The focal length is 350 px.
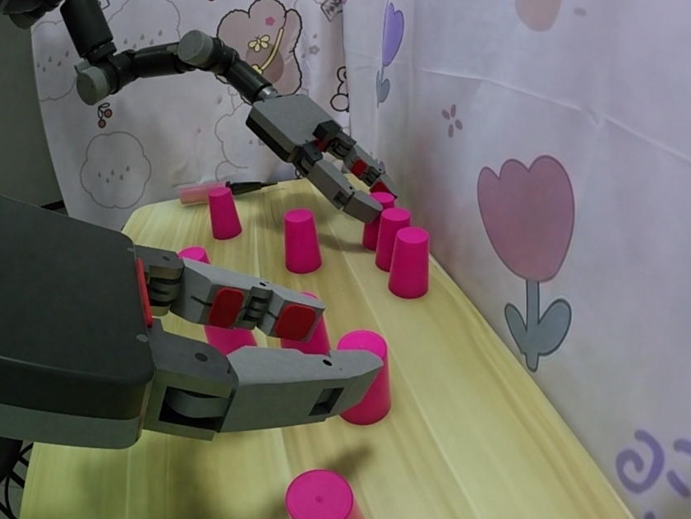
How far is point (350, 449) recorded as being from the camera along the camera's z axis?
11.69 inches

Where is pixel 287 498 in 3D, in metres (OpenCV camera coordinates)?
(-0.039, 0.150, 0.186)

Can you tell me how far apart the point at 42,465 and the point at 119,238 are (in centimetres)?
31.3

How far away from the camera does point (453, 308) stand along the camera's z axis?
455mm

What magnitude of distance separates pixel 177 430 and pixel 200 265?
127 millimetres

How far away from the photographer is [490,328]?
419 millimetres

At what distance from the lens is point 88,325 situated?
113mm

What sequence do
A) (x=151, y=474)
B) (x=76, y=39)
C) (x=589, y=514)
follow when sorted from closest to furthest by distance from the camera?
(x=589, y=514)
(x=151, y=474)
(x=76, y=39)

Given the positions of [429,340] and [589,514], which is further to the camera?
[429,340]

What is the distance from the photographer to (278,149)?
0.523m

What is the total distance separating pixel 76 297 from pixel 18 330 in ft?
0.126

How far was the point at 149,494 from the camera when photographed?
0.803ft

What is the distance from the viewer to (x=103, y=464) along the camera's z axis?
262 mm

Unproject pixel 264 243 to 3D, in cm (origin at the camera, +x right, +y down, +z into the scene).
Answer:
(-14.3, -2.9, 61.5)

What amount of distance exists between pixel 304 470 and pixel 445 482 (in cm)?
12.7

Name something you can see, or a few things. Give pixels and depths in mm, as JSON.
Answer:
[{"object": "pink cup", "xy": [297, 241], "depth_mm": 507}]

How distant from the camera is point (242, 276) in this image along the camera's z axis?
0.257 m

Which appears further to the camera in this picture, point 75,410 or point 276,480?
point 276,480
